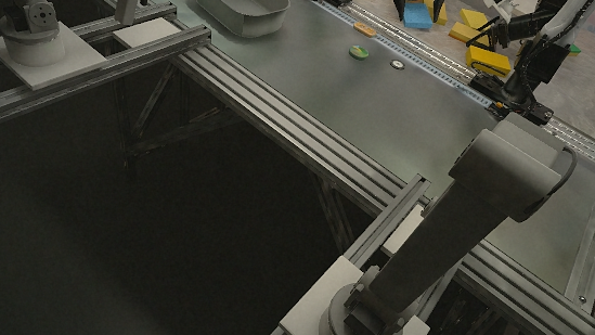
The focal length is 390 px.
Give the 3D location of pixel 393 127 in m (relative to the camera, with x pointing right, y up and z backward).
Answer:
(0.198, 0.082, -0.818)

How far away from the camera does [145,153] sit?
1427mm

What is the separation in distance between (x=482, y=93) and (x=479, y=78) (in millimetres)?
40

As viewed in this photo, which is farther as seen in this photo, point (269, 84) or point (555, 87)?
point (555, 87)

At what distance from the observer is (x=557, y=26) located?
0.866 metres

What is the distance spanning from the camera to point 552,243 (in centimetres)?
69.7

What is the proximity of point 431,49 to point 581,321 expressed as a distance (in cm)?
74.6

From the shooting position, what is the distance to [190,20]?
913 mm

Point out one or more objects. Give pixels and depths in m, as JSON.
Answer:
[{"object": "blue sponge", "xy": [413, 16], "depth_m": 1.155}]

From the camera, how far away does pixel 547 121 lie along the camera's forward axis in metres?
0.936

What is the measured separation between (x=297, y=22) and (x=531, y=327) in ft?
2.717

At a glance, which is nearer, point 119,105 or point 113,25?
point 113,25

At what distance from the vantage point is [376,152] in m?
0.753

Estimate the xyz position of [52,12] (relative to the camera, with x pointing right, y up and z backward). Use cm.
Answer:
(-37.0, 23.3, -59.2)

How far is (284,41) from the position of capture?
0.943 meters

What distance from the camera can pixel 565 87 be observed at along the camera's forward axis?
111.9cm

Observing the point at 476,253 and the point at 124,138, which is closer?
the point at 476,253

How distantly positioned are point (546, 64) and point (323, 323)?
81.9 centimetres
